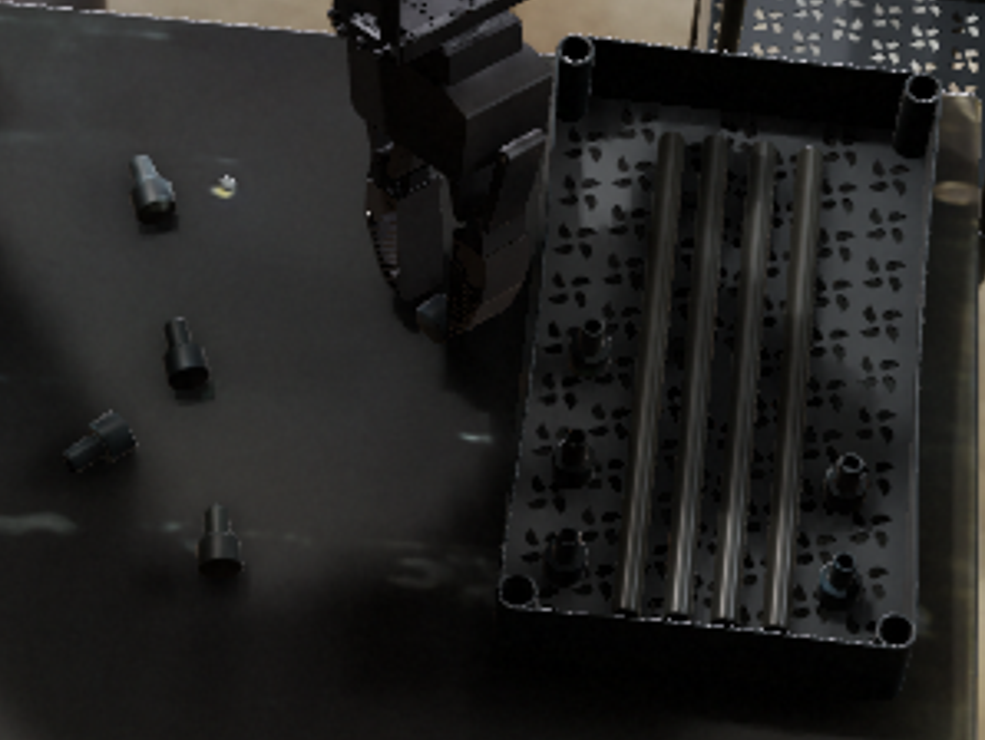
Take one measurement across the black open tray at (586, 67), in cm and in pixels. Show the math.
True size ≈ 19.7 cm
Opposite edges: (522, 345), (918, 389)
Size in the image = √((918 − 522)² + (389 − 345)²) = 398 px
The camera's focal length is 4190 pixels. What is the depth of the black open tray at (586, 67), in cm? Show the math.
Distance from the camera = focal length × true size / size in the image = 4190 × 19.7 / 398 = 207.4 cm
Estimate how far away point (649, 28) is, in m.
3.052
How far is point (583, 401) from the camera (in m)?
1.971
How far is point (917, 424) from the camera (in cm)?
192.5
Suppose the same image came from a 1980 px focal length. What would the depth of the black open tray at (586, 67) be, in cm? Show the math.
Distance from the camera = focal length × true size / size in the image = 1980 × 19.7 / 398 = 98.0 cm
